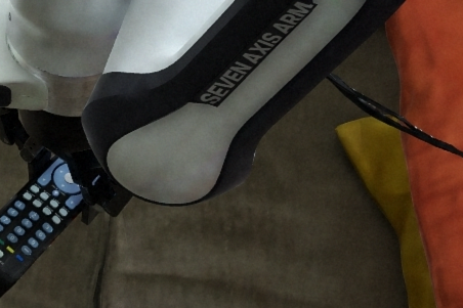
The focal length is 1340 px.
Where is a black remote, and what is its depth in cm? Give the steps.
Pixel: (41, 206)
Edge pixels: (1, 208), (43, 251)
Size in the image = sqrt((43 - 1)^2 + (251 - 208)^2) = 60 px
True size ≈ 4.8 cm
Distance = focal length * true size / size in the image = 1340 * 4.8 / 60 = 107.2 cm
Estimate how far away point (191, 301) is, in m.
1.21
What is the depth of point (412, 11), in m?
1.16
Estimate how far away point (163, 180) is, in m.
0.75
